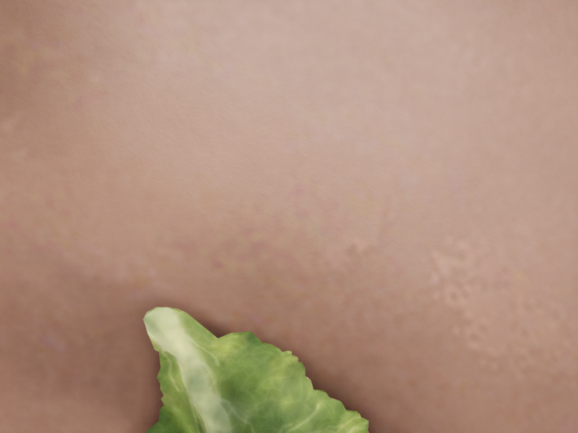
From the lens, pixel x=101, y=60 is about 193 mm away.
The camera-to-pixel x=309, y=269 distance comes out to 200 mm.
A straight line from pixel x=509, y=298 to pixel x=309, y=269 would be 62 mm long.
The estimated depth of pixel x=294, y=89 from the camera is 195 mm.
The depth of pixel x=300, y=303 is 201 mm.
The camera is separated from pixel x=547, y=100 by 197 mm.
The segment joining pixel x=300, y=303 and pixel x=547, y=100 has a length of 95 mm.
